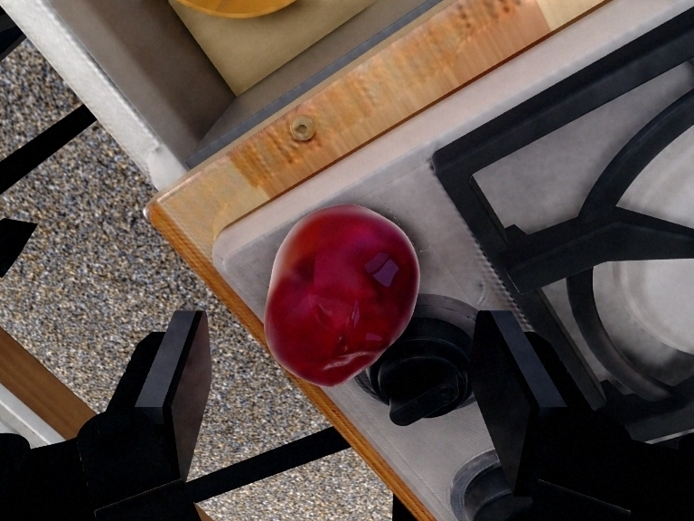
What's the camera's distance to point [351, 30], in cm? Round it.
21 centimeters.
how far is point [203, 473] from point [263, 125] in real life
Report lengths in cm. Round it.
104 centimeters.
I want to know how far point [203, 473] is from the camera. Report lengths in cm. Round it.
110 centimeters.
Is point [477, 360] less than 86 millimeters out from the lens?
No.
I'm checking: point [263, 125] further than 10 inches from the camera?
No.
